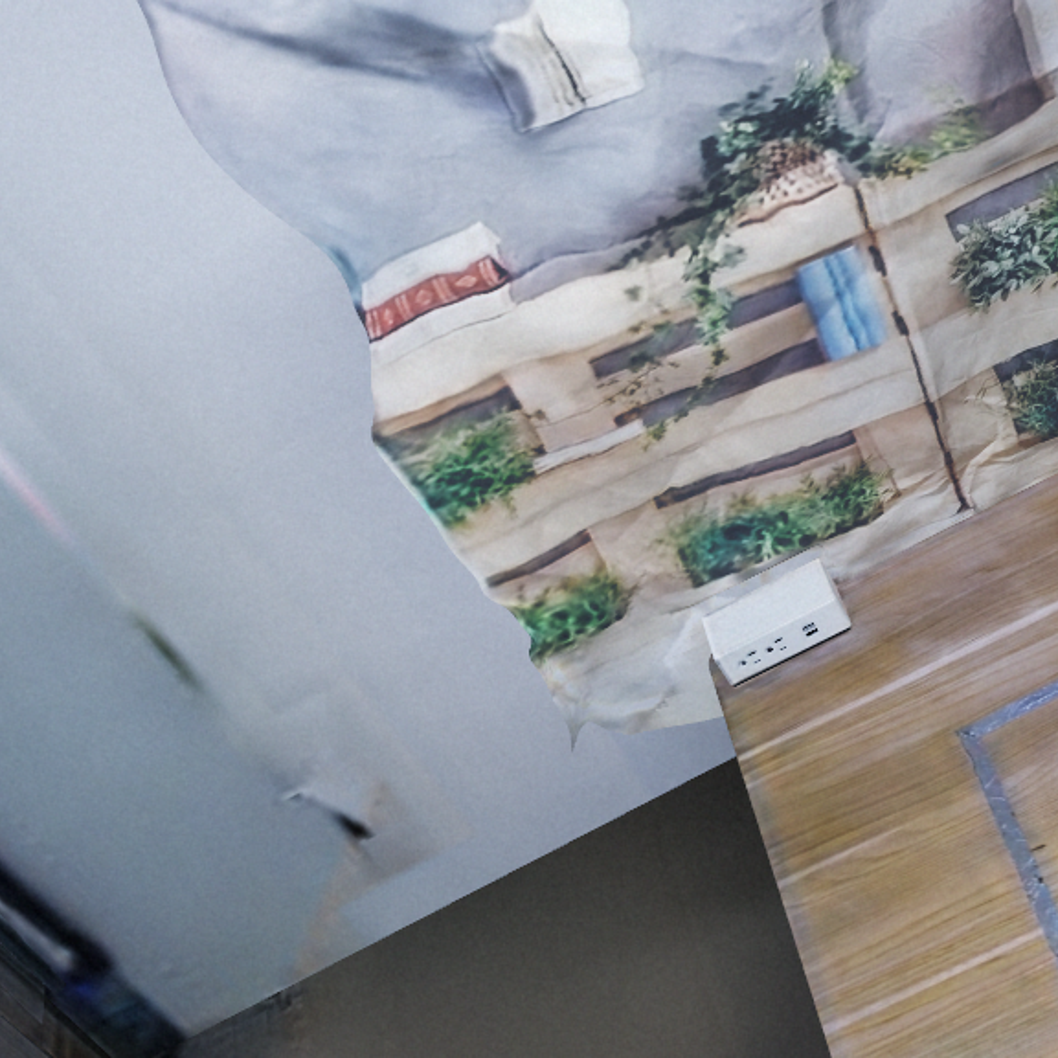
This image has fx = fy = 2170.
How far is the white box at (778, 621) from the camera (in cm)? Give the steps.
Physical size ≈ 14.2 cm
Edge pixels: (712, 654), (837, 592)
Size in pixels = √((837 − 712)² + (654 − 592)²) = 140 px
Distance = focal length × physical size ÷ size in pixels = 2170 × 14.2 ÷ 140 = 220.1 cm
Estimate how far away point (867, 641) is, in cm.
219.4
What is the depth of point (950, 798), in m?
2.009
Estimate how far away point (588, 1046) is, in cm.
312.9
